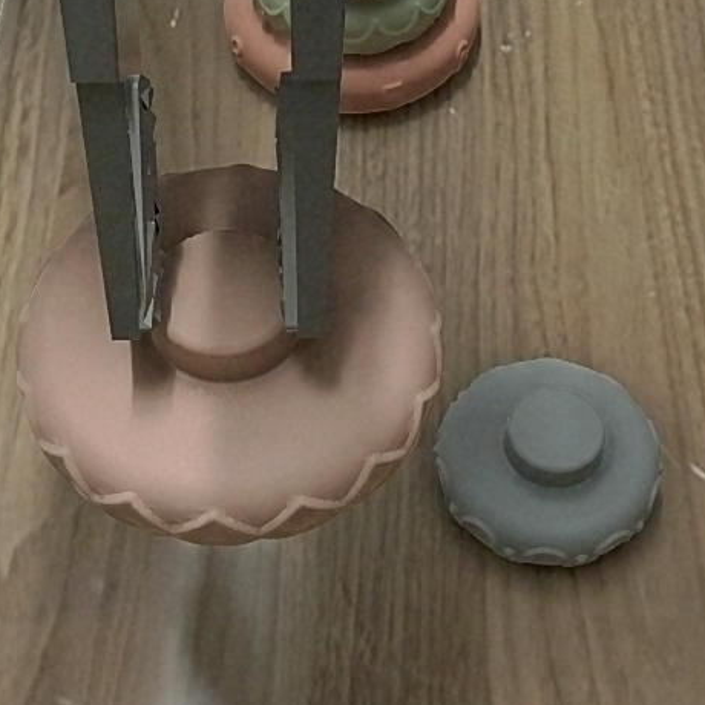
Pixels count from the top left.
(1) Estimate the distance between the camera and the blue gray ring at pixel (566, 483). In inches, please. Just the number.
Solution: 13.2
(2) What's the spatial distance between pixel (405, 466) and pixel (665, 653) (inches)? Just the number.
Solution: 3.4
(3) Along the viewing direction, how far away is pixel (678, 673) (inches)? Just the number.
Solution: 13.0
